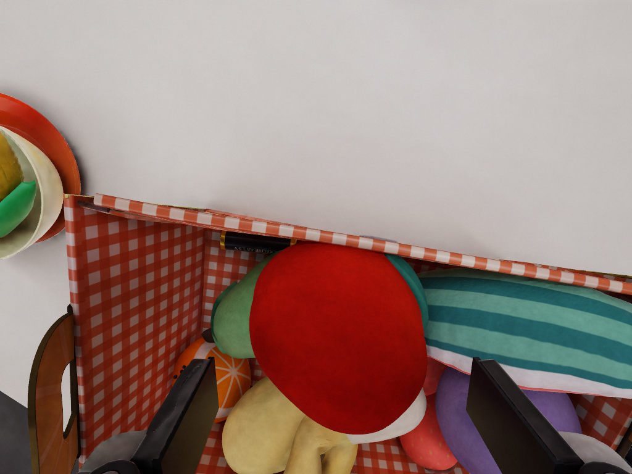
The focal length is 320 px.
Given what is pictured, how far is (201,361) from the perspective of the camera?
10.1 centimetres

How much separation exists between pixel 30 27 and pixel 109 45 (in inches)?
1.87

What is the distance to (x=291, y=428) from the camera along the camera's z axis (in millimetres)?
175

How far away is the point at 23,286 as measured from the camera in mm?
241

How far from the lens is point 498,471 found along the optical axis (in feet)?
0.492

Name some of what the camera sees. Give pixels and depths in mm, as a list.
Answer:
- red plush toy [325, 295]: 110 mm

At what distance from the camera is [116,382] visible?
0.553 ft

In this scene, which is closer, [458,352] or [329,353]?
[329,353]

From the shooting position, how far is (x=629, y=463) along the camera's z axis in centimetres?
25.0

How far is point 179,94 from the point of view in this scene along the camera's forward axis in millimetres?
205

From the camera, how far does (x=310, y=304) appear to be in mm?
109

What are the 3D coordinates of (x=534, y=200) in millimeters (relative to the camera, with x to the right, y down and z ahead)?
(152, -25, 222)

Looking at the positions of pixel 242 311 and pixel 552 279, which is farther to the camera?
pixel 242 311

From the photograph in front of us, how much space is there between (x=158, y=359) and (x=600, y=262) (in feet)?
1.026

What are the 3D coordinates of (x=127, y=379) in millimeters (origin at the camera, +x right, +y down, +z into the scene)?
(-103, 78, 176)

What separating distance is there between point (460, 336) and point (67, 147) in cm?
25.1

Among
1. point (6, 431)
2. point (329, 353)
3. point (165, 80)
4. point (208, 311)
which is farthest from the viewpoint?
point (6, 431)

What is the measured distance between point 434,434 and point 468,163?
176 mm
